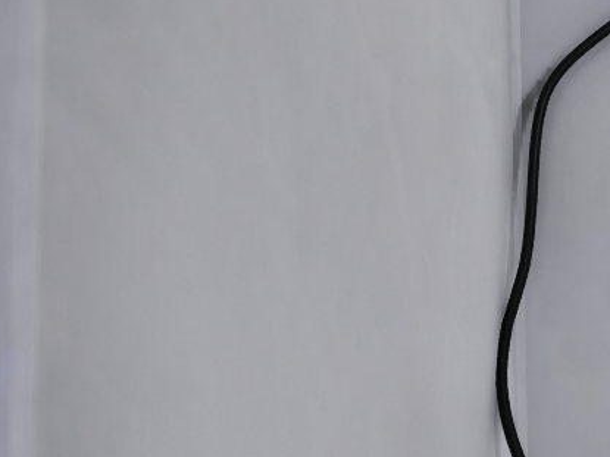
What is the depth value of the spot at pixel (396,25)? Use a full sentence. The spot at pixel (396,25) appears at a camera distance of 48.6 cm.
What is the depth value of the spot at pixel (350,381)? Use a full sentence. The spot at pixel (350,381) appears at a camera distance of 41.2 cm.
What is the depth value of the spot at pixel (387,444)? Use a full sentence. The spot at pixel (387,444) appears at a camera distance of 45.6 cm.
